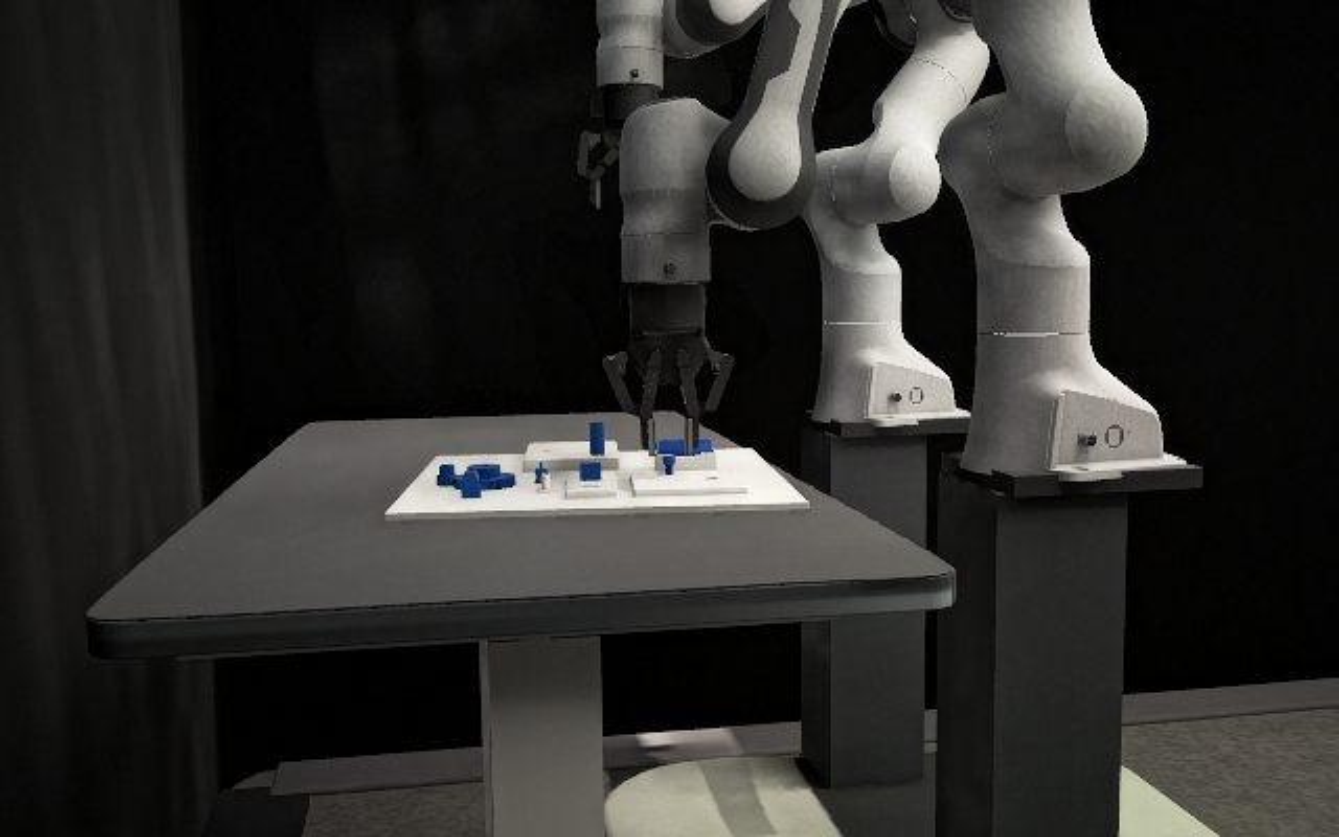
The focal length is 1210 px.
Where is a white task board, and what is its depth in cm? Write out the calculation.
Pixel: (624, 484)
Edges: (412, 482), (778, 473)
Span in pixels = √((778 − 412)² + (482 − 473)²) = 366 px
Physical span ≈ 38.4 cm
Distance from the camera = focal length × physical span / span in pixels = 1210 × 38.4 / 366 = 127.0 cm
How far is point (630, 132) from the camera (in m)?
1.173
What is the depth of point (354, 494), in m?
1.227
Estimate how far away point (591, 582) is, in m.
0.843
